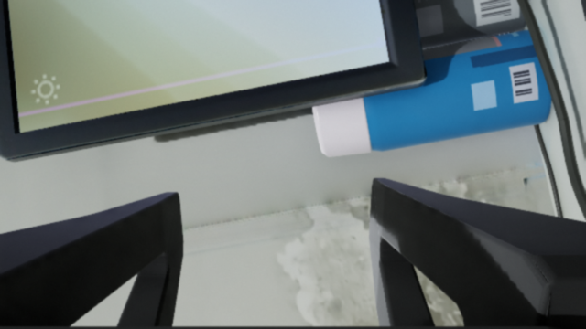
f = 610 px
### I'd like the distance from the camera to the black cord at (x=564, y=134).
About 37.0 centimetres

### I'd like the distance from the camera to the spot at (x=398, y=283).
About 11.0 centimetres

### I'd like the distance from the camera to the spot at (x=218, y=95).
About 43.4 centimetres

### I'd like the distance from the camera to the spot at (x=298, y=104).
About 42.5 centimetres

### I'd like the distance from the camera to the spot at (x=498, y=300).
About 5.7 centimetres

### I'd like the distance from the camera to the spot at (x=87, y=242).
About 7.5 centimetres

